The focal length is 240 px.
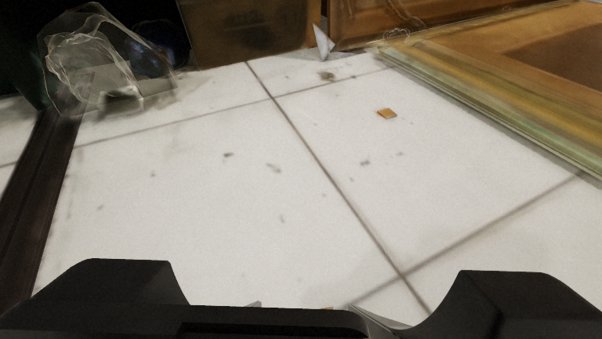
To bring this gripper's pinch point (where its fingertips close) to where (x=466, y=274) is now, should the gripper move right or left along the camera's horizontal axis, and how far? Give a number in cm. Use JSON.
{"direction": "right", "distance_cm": 3.1}

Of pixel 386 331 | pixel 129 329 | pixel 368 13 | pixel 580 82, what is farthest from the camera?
pixel 368 13

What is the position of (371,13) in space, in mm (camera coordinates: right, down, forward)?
(143, -313, 473)

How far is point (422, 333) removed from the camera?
0.208ft

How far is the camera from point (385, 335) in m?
0.085

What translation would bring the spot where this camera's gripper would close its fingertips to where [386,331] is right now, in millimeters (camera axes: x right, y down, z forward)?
(28, -28, -60)

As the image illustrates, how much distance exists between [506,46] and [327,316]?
2.007 feet

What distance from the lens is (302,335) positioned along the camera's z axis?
0.036 meters

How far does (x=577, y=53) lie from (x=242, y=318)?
2.192 feet

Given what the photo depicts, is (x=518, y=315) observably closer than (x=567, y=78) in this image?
Yes

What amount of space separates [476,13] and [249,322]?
0.796 metres

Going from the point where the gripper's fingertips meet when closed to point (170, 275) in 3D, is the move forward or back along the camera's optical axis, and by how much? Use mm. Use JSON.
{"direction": "back", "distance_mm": 94}

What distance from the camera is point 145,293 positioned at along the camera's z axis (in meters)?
0.043

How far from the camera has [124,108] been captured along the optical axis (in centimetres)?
35.1

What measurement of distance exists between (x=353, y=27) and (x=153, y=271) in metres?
0.541

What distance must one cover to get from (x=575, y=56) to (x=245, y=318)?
2.146 ft

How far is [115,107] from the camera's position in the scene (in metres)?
0.345

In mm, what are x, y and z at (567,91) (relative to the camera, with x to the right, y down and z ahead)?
(364, -106, 321)

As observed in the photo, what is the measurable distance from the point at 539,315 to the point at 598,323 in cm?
1.0

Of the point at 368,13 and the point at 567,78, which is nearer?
the point at 567,78

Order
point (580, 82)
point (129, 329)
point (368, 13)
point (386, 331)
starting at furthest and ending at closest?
point (368, 13), point (580, 82), point (386, 331), point (129, 329)

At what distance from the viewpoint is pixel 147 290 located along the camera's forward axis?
1.73 inches

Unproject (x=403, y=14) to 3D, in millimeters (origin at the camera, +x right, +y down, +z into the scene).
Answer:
(217, -328, 498)

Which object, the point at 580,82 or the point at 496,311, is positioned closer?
the point at 496,311

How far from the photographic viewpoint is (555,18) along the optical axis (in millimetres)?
525

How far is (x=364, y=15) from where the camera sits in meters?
0.469

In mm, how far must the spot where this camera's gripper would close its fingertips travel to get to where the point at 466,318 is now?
116
